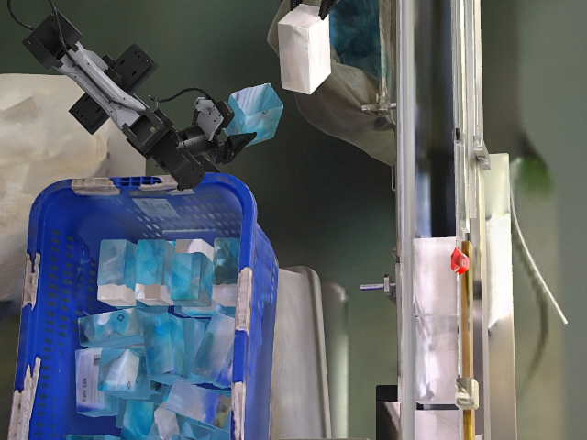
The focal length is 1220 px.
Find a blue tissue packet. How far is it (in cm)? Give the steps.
Location: (167, 351)
Endpoints: (161, 313), (167, 382)
Size in the image = sqrt((167 - 161)^2 + (382 - 313)^2) = 69 px
Real size ≈ 15.7 cm
Depth = focal length * real size / size in the image = 1220 * 15.7 / 69 = 277.6 cm
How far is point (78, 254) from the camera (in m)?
2.753
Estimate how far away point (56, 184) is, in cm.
262.0
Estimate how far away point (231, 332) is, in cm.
257.2
